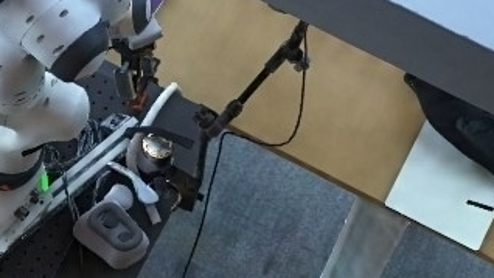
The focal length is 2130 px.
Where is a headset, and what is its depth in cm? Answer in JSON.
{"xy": [106, 238], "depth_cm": 383.7}
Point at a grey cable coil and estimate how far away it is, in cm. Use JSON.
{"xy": [55, 165], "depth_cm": 393.7}
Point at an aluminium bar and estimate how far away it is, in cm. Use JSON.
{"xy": [118, 151], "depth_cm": 395.4}
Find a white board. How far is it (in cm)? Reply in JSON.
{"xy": [434, 165], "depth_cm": 417.4}
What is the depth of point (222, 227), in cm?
487.2
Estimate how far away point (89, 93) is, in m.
4.047
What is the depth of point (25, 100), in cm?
339.7
